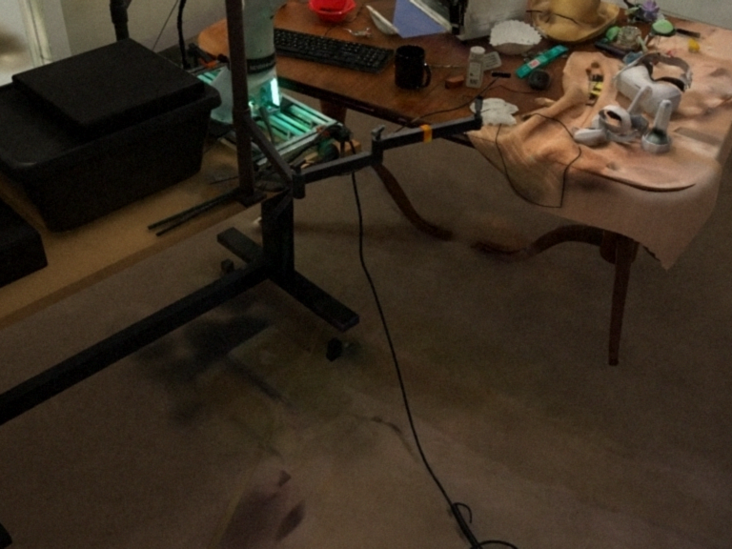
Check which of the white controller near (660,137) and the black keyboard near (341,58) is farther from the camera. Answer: Farther: the black keyboard
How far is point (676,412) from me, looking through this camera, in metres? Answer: Point (676,412) sits about 2.55 meters away.
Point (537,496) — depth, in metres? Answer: I'd say 2.32 meters.
